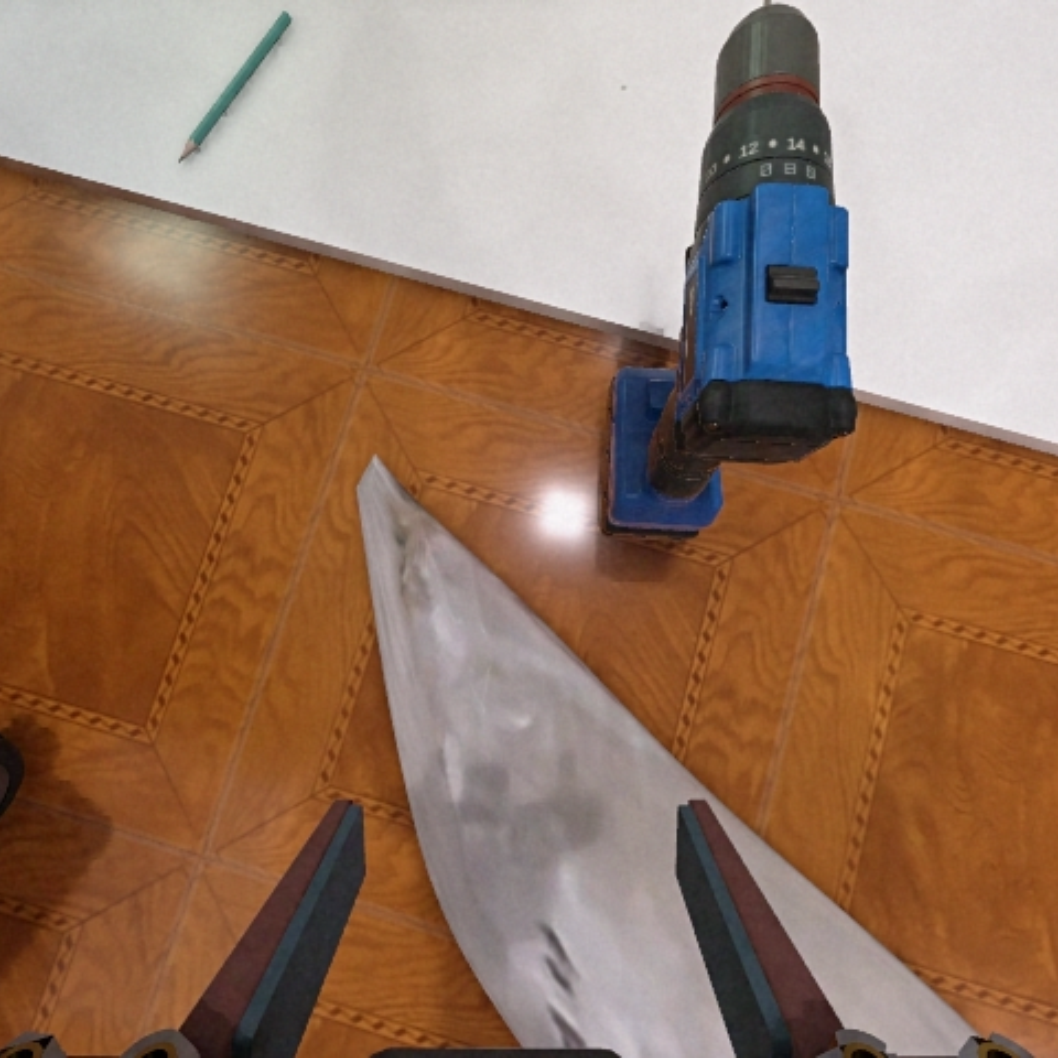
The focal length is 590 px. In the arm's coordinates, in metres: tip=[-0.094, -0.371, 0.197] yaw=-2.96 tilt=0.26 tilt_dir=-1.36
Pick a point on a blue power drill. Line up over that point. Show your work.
Blue power drill: pixel (774, 168)
Spot straight below the gripper: (531, 674)
Offset right in the image ≈ 0.090 m
Offset up in the image ≈ 0.212 m
Image right, in the arm's axes = (cos(yaw), sin(yaw)) = (cos(-2.96), sin(-2.96)) = (-0.984, -0.181)
Image up, in the arm's axes = (-sin(yaw), cos(yaw)) = (0.181, -0.984)
Move = offset right · image right + offset up · image up = 0.090 · (-0.984, -0.181) + 0.212 · (0.181, -0.984) = (-0.050, -0.225) m
Goal = tip + move = (-0.094, -0.371) + (-0.050, -0.225) = (-0.144, -0.596) m
Distance to move = √((-0.050)² + (-0.225)²) = 0.230 m
Lined up to begin with (within 0.02 m)? 0.230 ≥ 0.02, so no
